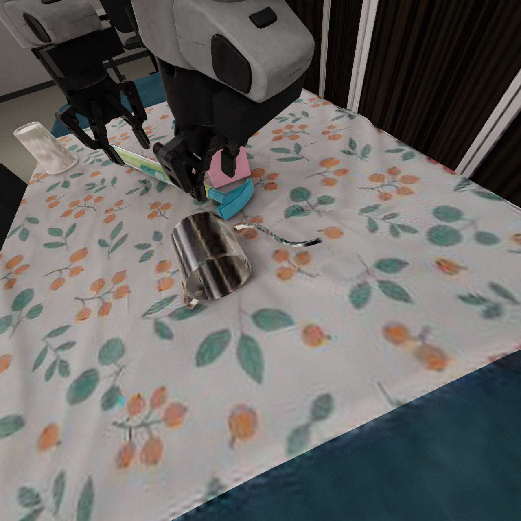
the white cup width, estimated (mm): 63
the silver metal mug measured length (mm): 102
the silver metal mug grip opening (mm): 67
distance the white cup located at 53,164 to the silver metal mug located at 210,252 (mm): 565
